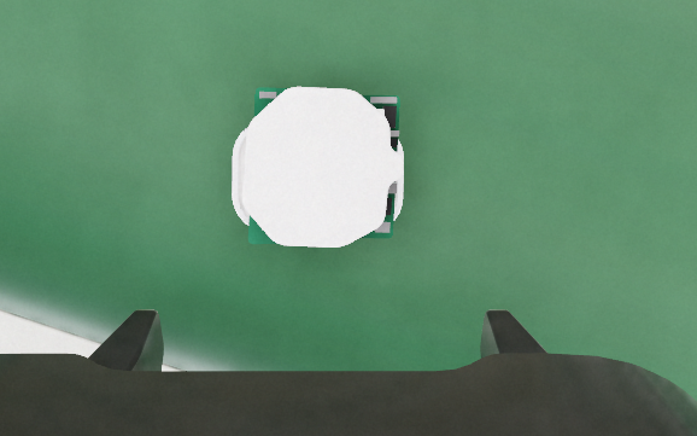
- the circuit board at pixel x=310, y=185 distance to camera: 19.2 cm
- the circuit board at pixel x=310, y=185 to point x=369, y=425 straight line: 15.9 cm
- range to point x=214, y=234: 24.6 cm
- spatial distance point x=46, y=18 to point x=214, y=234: 8.1 cm
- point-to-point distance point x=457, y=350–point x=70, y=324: 11.6 cm
